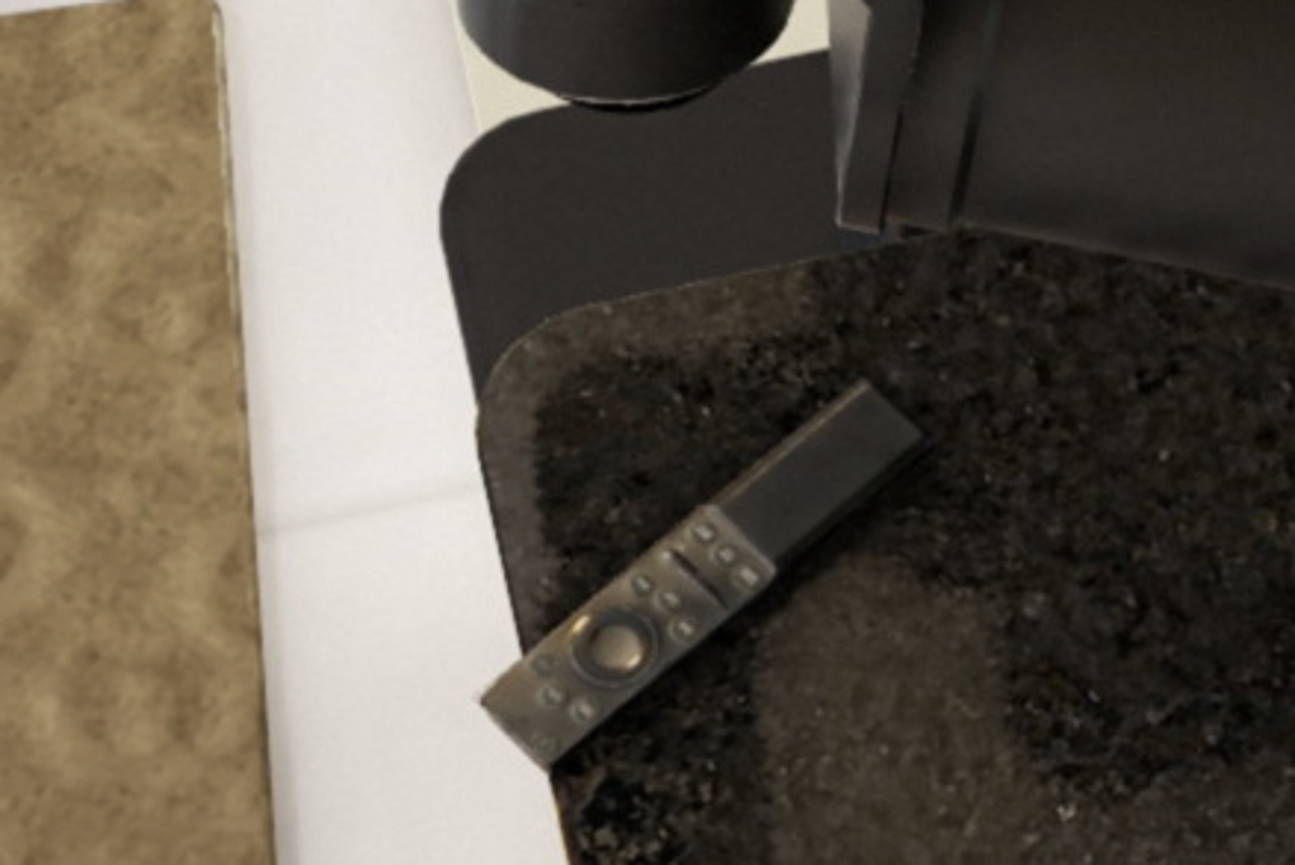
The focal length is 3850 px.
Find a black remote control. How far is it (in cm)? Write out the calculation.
Pixel: (679, 571)
Endpoints: (510, 737), (899, 410)
Apparent span = sqrt((899 - 510)^2 + (737 - 410)^2) = 508 px
True span: about 16.2 cm
Depth = focal length * true span / apparent span = 3850 * 16.2 / 508 = 122.8 cm
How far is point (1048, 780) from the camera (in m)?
1.155
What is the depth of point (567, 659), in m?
1.171
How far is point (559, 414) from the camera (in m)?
1.233
